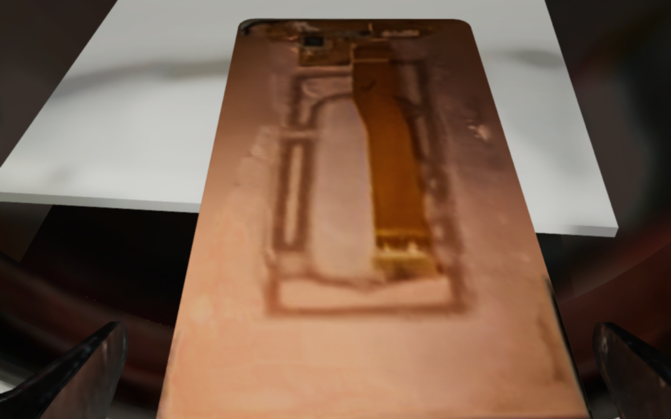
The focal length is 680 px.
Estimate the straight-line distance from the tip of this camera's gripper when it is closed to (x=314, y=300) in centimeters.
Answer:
0.9

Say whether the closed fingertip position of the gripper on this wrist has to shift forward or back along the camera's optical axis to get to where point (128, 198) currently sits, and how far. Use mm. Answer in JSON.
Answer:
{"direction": "forward", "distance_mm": 25}

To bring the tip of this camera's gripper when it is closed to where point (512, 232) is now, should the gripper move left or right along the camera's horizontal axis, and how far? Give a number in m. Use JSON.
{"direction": "right", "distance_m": 0.033}

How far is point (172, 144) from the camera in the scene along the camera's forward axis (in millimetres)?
171

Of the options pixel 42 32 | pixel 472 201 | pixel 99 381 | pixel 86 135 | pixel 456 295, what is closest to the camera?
pixel 99 381

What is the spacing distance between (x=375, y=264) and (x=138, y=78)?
97 mm

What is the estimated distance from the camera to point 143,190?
0.158m

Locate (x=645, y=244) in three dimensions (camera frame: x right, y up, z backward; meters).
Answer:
(0.067, -0.008, -0.147)

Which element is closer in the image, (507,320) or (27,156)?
(507,320)

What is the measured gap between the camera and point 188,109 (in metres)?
0.182

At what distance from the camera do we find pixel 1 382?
0.603ft

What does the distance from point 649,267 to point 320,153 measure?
78 mm

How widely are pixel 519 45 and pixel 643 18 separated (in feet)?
0.123

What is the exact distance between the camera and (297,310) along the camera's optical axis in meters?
0.130

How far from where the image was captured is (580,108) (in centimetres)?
19.1

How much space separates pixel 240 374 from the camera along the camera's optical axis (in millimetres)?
119

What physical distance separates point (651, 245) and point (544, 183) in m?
0.027

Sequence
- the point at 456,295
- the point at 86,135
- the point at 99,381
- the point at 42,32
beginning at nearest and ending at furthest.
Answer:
the point at 99,381, the point at 456,295, the point at 86,135, the point at 42,32

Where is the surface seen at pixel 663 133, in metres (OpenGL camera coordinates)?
(0.075, 0.017, -0.156)

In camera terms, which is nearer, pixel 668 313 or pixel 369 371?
pixel 369 371

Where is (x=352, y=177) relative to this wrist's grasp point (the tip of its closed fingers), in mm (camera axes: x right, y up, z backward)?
(-1, 28, -28)

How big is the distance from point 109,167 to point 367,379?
0.085 meters

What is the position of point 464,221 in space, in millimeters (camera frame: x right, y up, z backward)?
(28, -3, -148)

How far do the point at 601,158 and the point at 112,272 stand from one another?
0.129m

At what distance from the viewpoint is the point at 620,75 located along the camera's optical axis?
181mm

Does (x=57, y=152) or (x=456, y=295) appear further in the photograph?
(x=57, y=152)

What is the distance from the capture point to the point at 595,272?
15.4cm
